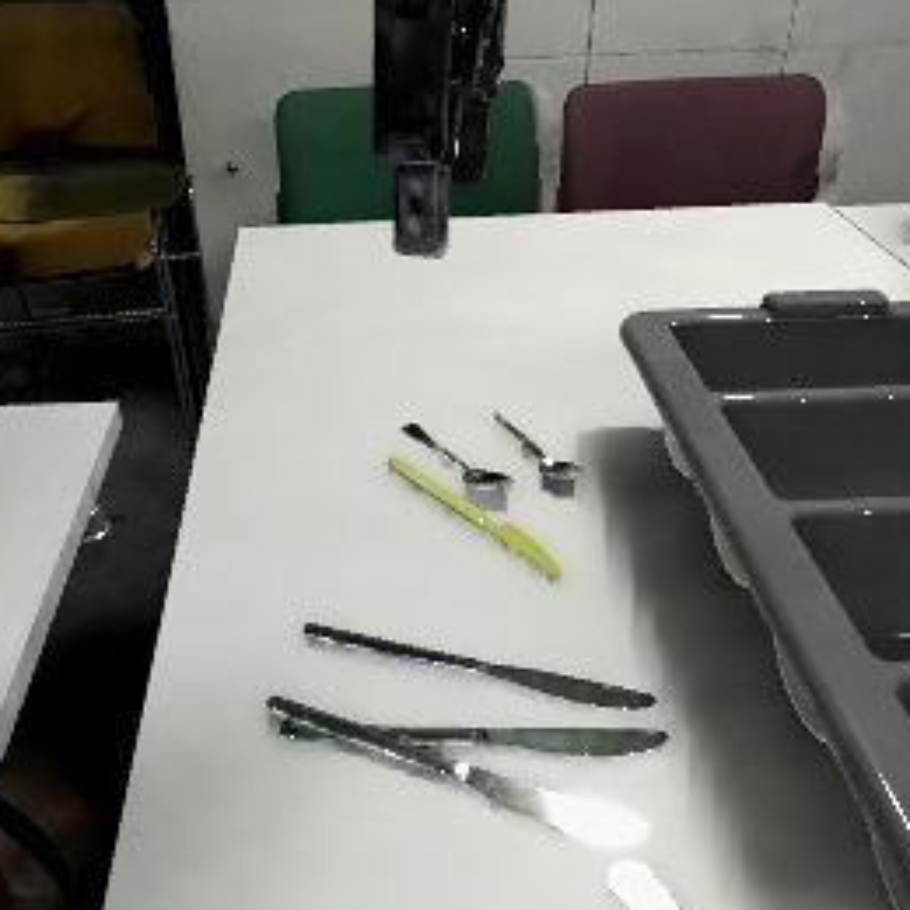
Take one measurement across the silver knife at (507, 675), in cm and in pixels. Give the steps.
Physical size ≈ 21.2 cm
Edges: (304, 634), (653, 705)
Apparent size = sqrt((653 - 304)^2 + (705 - 634)^2) = 356 px
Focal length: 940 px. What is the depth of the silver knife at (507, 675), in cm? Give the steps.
Depth = focal length * physical size / apparent size = 940 * 21.2 / 356 = 56.0 cm
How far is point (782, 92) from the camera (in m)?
1.634
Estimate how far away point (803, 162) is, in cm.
168.2
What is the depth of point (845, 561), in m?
0.537
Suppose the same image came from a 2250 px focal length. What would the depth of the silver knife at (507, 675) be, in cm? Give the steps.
Depth = focal length * physical size / apparent size = 2250 * 21.2 / 356 = 134.0 cm
